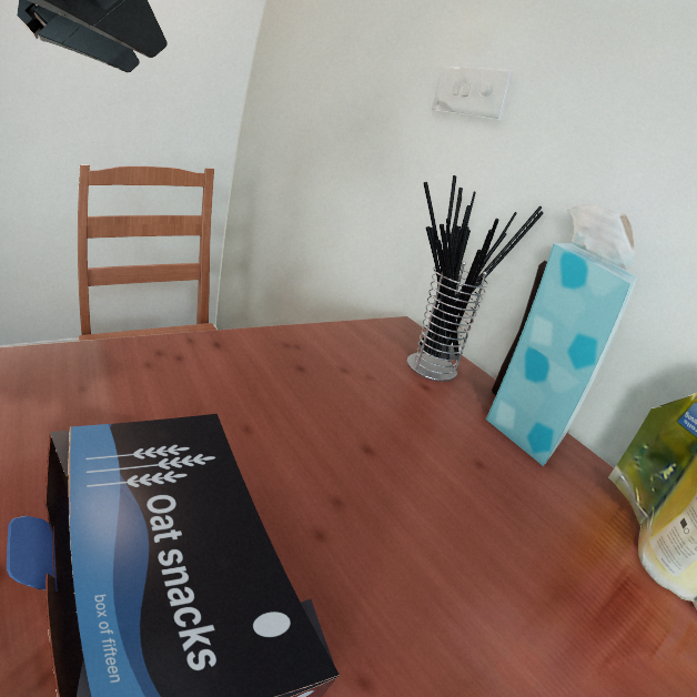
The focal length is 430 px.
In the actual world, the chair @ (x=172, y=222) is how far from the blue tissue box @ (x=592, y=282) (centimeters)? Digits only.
111.1

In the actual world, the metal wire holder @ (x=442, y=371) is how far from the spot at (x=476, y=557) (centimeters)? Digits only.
35.5

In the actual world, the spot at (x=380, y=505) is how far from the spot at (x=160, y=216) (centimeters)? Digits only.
106.4

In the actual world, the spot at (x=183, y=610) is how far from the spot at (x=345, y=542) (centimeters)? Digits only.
19.3

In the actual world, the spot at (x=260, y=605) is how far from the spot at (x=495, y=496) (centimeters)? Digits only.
32.2

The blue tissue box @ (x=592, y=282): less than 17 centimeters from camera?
nope

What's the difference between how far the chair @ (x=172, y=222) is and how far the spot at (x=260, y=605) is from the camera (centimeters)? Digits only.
95.0

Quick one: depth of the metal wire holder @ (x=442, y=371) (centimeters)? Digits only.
67.6

